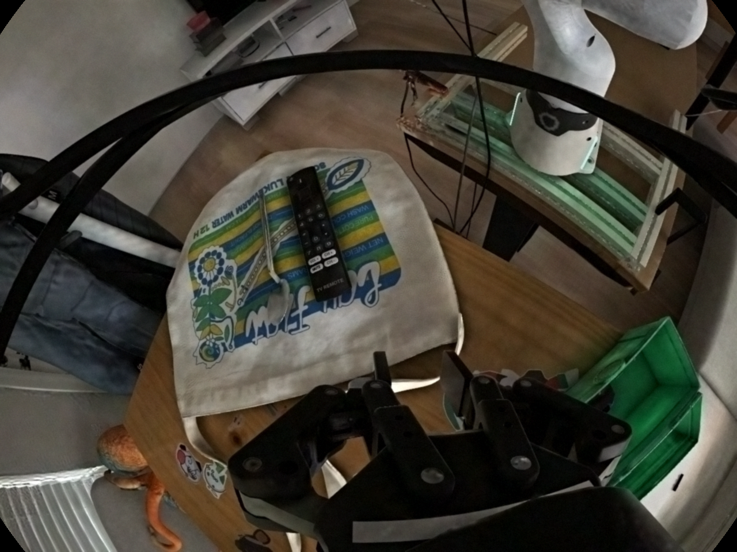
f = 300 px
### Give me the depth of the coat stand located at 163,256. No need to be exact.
Somewhere near 53 cm.

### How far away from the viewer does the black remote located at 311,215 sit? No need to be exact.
Maybe 30 cm.

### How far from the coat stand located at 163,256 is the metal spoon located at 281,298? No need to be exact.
Best guess: 42 cm.

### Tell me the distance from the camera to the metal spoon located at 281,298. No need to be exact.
Depth: 29 cm.

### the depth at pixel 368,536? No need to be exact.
The camera is 5 cm from pixel 368,536.

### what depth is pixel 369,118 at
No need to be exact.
Close to 153 cm.

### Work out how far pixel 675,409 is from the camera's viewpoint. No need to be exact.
14 cm.

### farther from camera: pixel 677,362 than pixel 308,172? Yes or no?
No

